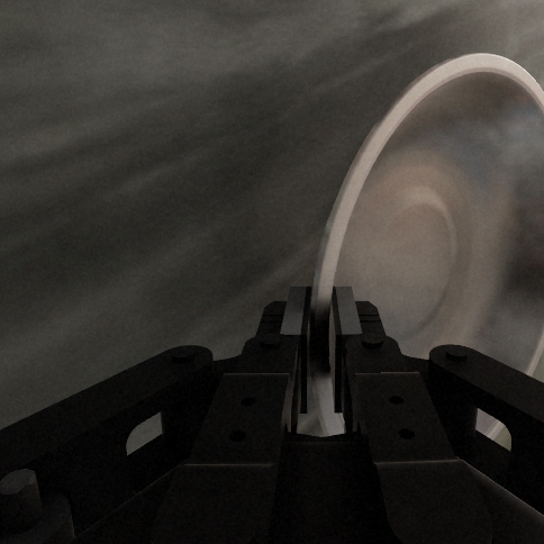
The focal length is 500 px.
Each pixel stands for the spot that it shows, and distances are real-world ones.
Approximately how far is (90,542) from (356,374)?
0.047 m

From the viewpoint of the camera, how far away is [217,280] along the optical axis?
19.0 centimetres

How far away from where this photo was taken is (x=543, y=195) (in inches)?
8.67

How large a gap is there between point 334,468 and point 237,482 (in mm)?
20

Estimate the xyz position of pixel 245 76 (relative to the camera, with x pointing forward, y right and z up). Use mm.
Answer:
(177, -8, 70)

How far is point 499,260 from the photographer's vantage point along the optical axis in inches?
9.45

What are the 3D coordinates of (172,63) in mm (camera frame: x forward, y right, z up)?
(162, -30, 67)

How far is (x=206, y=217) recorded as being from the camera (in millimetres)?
181

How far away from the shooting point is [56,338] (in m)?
0.161

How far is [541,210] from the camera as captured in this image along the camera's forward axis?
225 millimetres

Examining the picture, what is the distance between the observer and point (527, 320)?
0.236 metres

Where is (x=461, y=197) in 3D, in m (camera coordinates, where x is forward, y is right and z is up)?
(0.222, 0.090, 0.036)

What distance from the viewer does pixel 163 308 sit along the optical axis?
0.589 ft

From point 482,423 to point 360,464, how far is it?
6.67 inches

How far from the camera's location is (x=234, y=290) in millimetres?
195
